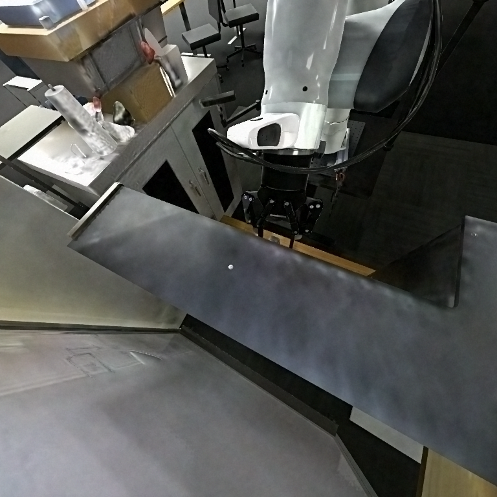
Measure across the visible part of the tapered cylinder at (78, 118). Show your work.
Actual size ≈ 7.1 cm
Opposite edges: (71, 126), (87, 111)
Size in the image = √((87 − 71)² + (126 − 111)²) = 22 px
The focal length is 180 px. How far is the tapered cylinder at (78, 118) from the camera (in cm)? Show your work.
Depth = focal length × actual size / size in the image = 180 × 7.1 / 22 = 58.1 cm
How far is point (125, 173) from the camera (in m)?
0.737
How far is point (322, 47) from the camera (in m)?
0.184
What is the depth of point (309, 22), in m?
0.173
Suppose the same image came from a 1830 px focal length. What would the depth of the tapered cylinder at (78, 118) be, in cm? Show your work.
Depth = focal length × actual size / size in the image = 1830 × 7.1 / 22 = 590.6 cm
